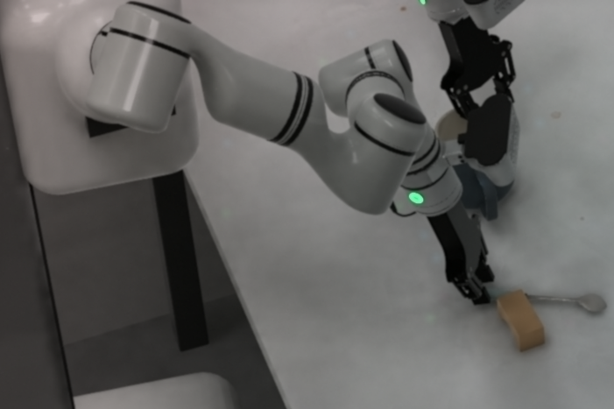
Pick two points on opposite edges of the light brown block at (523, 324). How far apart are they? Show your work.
Physical size ~ 6.6 cm
Opposite edges: (505, 294), (536, 346)
Size in pixels = sqrt((536 - 505)**2 + (346 - 294)**2) = 61 px
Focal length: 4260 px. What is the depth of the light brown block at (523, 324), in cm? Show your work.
Depth = focal length * physical size / size in pixels = 4260 * 6.6 / 61 = 460.9 cm
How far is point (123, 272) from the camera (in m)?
5.47
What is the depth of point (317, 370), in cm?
448.9
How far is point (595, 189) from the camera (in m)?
4.63
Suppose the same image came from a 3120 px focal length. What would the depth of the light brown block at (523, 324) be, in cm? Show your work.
Depth = focal length * physical size / size in pixels = 3120 * 6.6 / 61 = 337.6 cm
